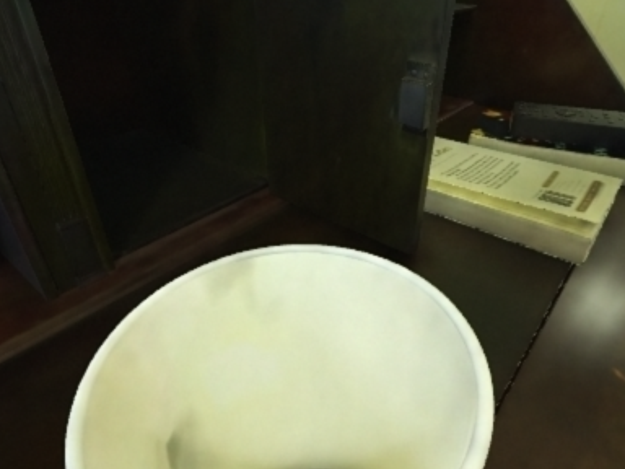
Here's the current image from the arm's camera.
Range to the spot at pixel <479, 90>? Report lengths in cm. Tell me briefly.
Roughly 63.0 cm from the viewpoint.
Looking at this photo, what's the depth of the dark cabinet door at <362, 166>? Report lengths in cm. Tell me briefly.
Maybe 30.2 cm.
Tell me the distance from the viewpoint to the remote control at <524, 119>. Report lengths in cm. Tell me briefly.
I'd say 42.0 cm.
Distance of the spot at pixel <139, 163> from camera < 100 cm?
yes
